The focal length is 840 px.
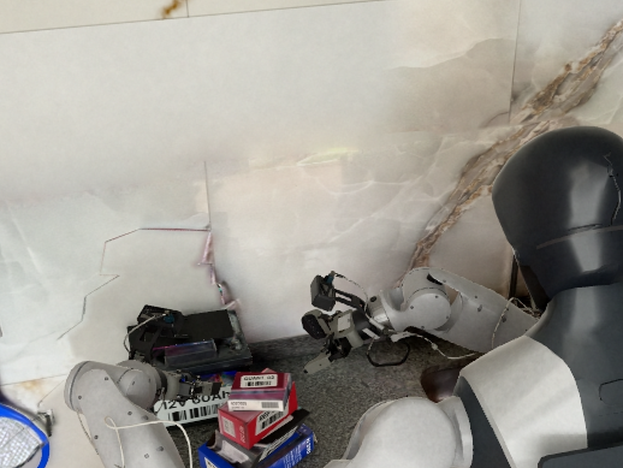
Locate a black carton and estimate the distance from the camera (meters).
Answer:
(288,426), 1.550 meters

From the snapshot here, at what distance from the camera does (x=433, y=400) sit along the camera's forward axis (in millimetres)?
1890

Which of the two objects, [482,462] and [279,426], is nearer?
[482,462]

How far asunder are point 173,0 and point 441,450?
0.886 metres

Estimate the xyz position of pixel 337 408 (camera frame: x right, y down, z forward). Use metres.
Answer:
(0.054, 0.363, 1.737)

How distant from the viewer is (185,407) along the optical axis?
1679mm

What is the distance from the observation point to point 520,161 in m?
1.067

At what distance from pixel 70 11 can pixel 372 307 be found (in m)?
0.722

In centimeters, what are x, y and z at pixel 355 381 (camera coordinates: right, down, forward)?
(9.5, 32.1, 180.9)

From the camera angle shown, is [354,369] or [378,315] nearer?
[378,315]

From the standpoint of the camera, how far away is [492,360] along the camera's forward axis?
43.26 inches

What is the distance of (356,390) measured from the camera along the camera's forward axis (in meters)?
1.785

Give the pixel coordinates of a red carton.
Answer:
(249, 431)

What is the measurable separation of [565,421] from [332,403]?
79.3cm

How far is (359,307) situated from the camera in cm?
143.6

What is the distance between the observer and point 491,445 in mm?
1051

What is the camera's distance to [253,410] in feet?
4.890

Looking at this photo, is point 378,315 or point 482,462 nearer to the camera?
point 482,462

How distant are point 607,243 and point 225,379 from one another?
89.8cm
